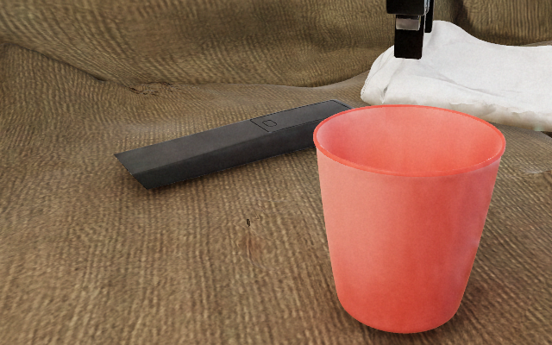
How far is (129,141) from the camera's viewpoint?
51.4 cm

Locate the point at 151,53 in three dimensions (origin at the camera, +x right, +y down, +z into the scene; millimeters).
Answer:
(-115, -110, 609)

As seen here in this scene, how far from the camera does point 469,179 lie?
246mm

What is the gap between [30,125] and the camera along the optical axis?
0.52 m

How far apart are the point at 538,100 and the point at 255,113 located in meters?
0.23

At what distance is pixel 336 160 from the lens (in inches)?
9.98

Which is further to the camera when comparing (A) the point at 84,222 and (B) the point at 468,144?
(A) the point at 84,222

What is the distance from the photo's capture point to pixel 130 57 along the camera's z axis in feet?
1.99

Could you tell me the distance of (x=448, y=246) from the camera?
258mm

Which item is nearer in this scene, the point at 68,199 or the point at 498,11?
the point at 68,199

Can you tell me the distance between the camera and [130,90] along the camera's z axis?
0.60 metres

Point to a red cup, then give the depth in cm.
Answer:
(424, 159), 31.2 cm

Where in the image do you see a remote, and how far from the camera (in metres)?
(246, 139), 0.456 metres

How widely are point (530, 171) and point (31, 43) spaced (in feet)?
1.37

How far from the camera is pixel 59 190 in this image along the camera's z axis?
442 mm

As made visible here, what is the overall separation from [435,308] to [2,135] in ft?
1.24

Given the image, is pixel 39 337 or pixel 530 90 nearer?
pixel 39 337

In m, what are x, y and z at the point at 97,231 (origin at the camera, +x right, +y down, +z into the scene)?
(-0.105, 0.035, 0.387)

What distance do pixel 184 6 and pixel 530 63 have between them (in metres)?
0.31
